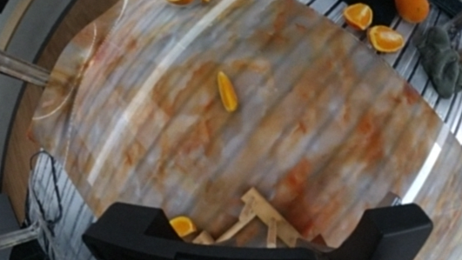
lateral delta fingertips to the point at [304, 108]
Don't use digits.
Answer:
fifty-six millimetres to the right
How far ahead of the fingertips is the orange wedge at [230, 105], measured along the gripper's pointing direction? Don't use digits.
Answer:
one hundred seventy-five millimetres
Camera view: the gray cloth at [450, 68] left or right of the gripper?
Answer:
right
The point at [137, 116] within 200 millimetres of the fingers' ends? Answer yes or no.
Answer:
no
